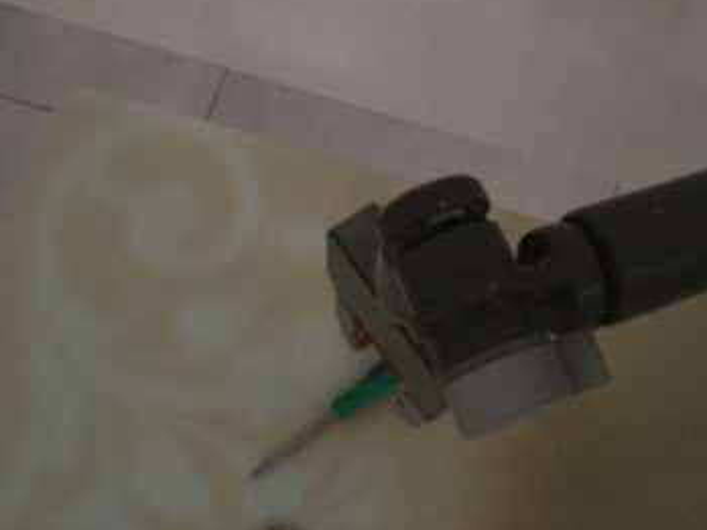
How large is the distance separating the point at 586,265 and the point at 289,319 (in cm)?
52.9

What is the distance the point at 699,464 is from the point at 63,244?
0.67 m

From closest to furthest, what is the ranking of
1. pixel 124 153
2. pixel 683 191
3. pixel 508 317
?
pixel 508 317 < pixel 683 191 < pixel 124 153

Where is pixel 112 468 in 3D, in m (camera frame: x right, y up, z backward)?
(-0.224, -0.191, -0.921)

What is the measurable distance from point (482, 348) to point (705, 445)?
55.7 centimetres

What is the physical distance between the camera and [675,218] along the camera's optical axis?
47.9cm

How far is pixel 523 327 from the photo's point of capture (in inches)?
17.56

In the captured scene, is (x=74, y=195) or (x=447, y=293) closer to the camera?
(x=447, y=293)

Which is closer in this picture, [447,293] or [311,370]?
[447,293]

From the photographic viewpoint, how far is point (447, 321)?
1.477ft

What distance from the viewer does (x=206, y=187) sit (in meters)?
1.01

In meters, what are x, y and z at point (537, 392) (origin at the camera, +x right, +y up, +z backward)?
(0.085, -0.059, -0.435)

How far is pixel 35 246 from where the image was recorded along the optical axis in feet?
3.26

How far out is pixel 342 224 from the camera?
65.5cm

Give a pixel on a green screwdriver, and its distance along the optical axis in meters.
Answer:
(382, 374), 0.910 meters

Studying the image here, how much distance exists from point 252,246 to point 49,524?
0.32 meters

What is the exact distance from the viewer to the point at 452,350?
0.45m

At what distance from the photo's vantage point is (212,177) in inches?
39.76
